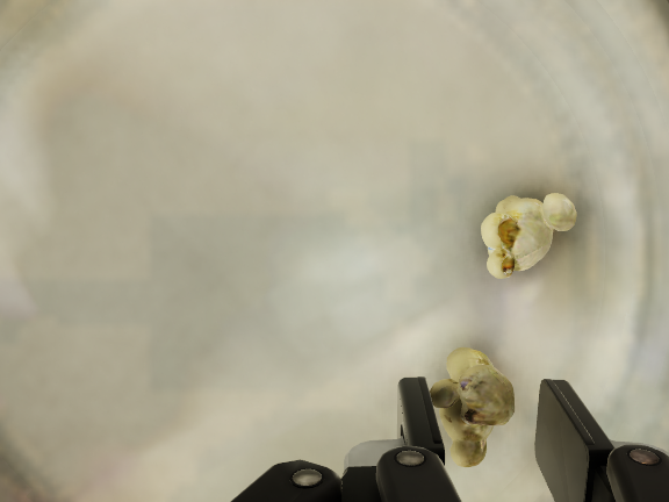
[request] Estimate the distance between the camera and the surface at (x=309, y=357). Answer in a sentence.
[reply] It's roughly 18.3 centimeters from the lens.
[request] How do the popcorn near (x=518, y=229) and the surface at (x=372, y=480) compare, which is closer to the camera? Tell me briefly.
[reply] Looks like the surface at (x=372, y=480).
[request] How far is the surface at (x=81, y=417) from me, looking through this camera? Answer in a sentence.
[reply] I'd estimate 18.0 centimeters.
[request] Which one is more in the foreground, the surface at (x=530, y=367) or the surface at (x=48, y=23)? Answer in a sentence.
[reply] The surface at (x=48, y=23) is closer.
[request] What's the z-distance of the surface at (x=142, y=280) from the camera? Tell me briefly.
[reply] 17.4 centimeters or so.
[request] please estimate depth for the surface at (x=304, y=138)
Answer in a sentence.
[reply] Its depth is about 17.0 centimeters.
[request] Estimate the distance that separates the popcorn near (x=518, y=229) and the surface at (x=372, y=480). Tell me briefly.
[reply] Approximately 7.5 centimeters.
